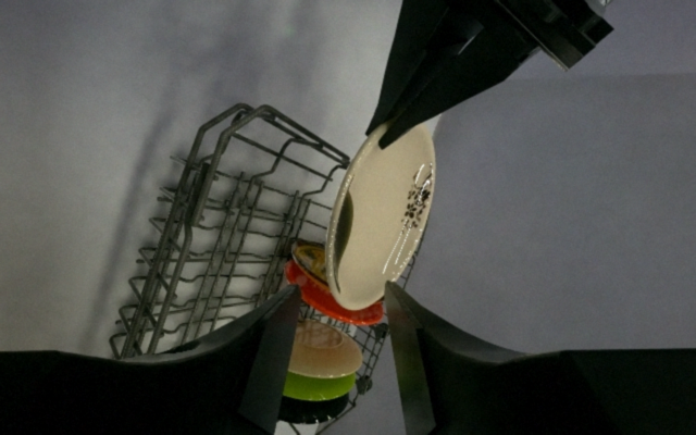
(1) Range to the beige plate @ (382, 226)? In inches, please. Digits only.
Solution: 8.9
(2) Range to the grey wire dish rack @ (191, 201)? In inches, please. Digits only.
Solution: 7.0
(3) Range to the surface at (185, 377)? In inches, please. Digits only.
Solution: 2.1
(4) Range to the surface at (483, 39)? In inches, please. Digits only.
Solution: 4.1
